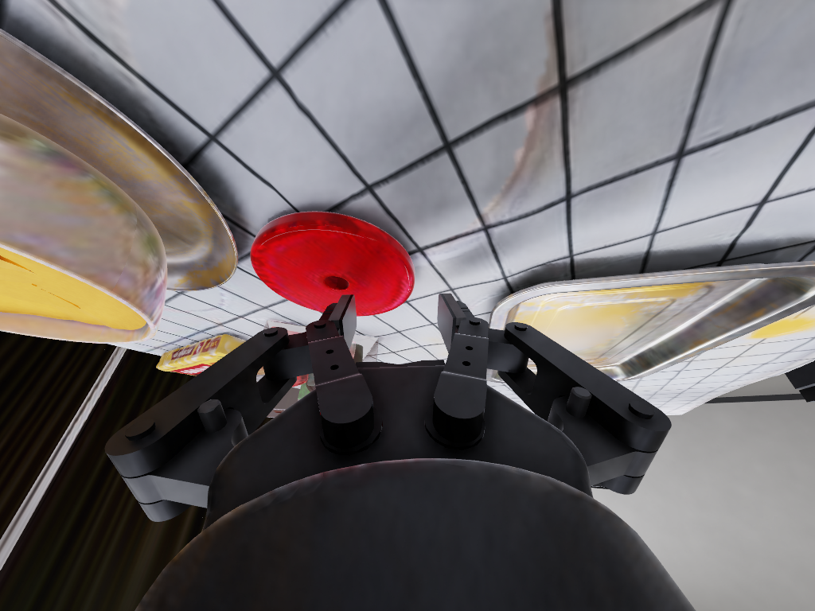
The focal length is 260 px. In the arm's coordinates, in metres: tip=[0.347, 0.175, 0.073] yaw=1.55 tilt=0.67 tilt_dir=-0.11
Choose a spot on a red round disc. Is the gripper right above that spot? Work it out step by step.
Red round disc: at (333, 268)
Going straight down, the gripper lands at: (398, 286)
Offset right in the image ≈ -0.038 m
Offset up in the image ≈ 0.016 m
Image right, in the arm's axes = (cos(yaw), sin(yaw)) = (cos(1.55), sin(1.55)) = (0.021, 1.000)
Image up, in the arm's axes = (-sin(yaw), cos(yaw)) = (-1.000, 0.021)
Move = offset right · image right + offset up · image up = -0.038 · (0.021, 1.000) + 0.016 · (-1.000, 0.021) = (-0.017, -0.038) m
Target = tip + move = (0.347, 0.175) + (-0.017, -0.038) = (0.330, 0.137) m
Distance to move = √((-0.017)² + (-0.038)²) = 0.042 m
Lined up (within 0.02 m)? 0.042 ≥ 0.02, so no
